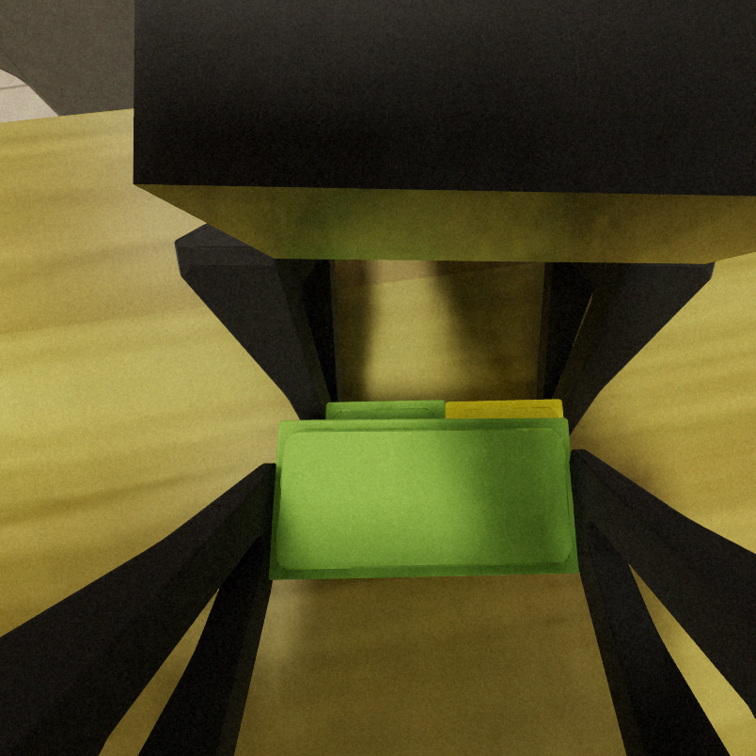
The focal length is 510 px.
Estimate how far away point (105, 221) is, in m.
0.188
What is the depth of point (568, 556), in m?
0.100
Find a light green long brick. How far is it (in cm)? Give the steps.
Location: (331, 479)
Edges: (273, 500), (571, 494)
Size in pixels = sqrt((571 - 273)**2 + (500 - 494)**2) = 298 px
Actual size ~ 6.0 cm
Depth = focal length * actual size / size in pixels = 510 * 6.0 / 298 = 10.3 cm
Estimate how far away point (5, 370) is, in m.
0.171
